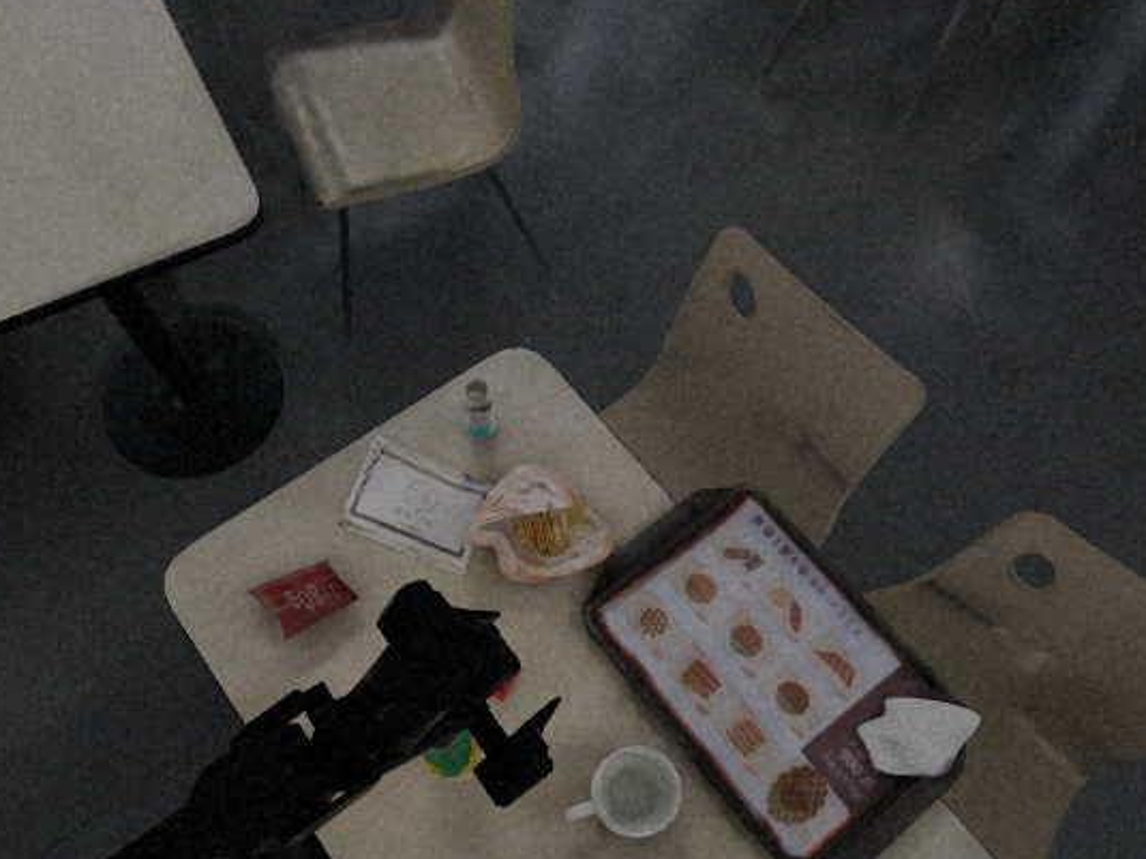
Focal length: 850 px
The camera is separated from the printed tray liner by 41 inches.
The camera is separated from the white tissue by 38 inches.
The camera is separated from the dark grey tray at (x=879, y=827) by 37 inches.
